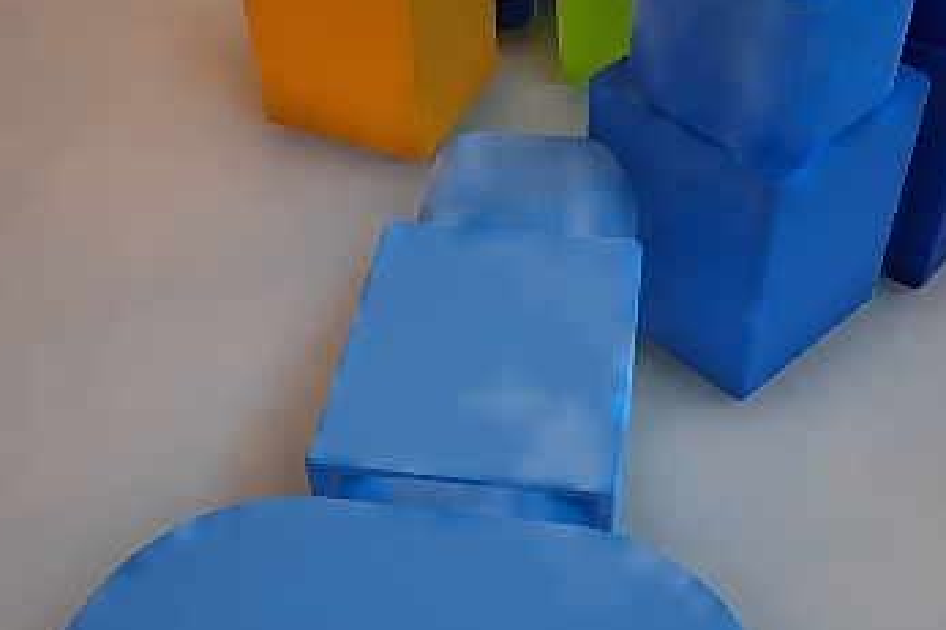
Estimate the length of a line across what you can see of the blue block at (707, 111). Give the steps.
True span ≈ 4.3 cm
Opposite edges: (589, 79), (907, 166)
Apparent span = sqrt((907 - 589)^2 + (166 - 79)^2) = 330 px
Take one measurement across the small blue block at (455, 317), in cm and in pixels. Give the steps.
True span ≈ 3.1 cm
Opposite edges: (357, 305), (634, 340)
Apparent span = sqrt((634 - 357)^2 + (340 - 305)^2) = 279 px
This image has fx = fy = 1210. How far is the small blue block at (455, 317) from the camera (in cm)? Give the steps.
Distance from the camera = focal length * true span / apparent span = 1210 * 3.1 / 279 = 13.4 cm
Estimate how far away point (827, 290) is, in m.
0.163
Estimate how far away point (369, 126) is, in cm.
20.0
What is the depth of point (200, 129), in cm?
20.9
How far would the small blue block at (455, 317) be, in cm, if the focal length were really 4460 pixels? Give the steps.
Distance from the camera = focal length * true span / apparent span = 4460 * 3.1 / 279 = 49.6 cm
